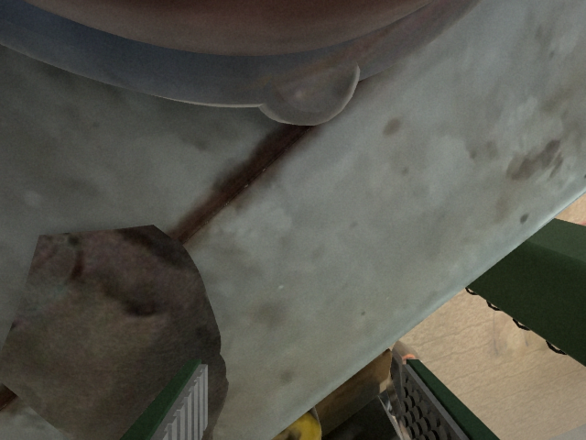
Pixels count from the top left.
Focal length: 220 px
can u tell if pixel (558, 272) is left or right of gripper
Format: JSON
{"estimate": "right"}
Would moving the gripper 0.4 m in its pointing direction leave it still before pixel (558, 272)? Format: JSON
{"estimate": false}
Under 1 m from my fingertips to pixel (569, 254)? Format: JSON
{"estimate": true}
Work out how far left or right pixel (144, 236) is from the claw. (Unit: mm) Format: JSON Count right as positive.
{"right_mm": -80}
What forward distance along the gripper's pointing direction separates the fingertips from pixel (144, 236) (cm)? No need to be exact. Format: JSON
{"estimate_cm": 3}
